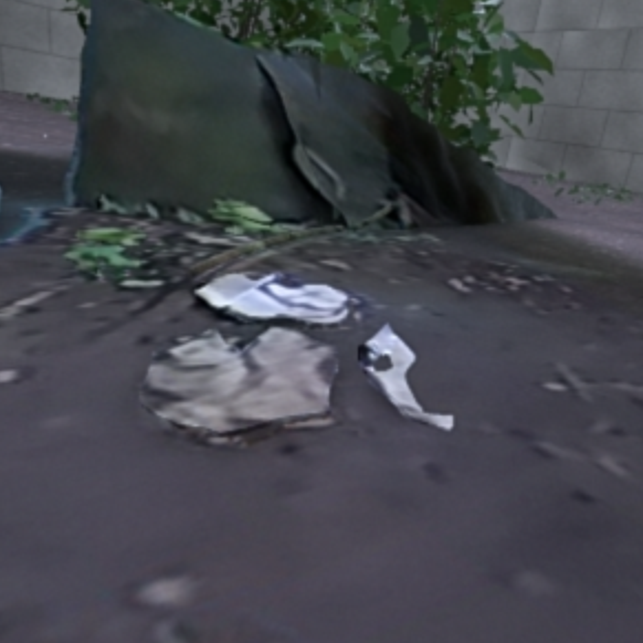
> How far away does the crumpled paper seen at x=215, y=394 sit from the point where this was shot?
Its depth is about 7.8 in.
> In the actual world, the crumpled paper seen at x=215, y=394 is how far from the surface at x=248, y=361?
The distance is about 1.0 in.
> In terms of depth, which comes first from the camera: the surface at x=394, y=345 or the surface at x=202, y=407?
the surface at x=202, y=407
